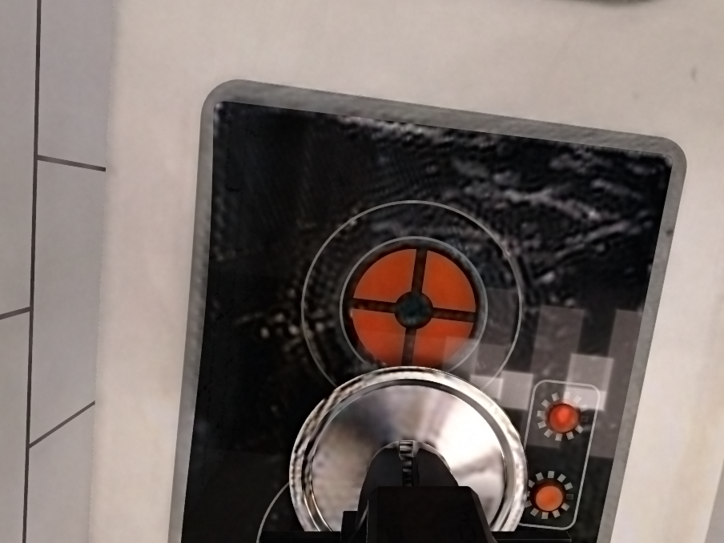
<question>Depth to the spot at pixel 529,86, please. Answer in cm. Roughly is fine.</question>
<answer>17</answer>
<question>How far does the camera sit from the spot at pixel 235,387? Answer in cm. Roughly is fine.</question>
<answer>18</answer>
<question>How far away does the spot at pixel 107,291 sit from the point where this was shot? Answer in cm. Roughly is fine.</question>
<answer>18</answer>
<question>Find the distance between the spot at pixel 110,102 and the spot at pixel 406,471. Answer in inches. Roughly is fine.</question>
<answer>7</answer>
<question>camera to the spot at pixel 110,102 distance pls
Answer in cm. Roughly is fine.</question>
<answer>17</answer>
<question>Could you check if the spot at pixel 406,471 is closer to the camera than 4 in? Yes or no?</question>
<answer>no</answer>
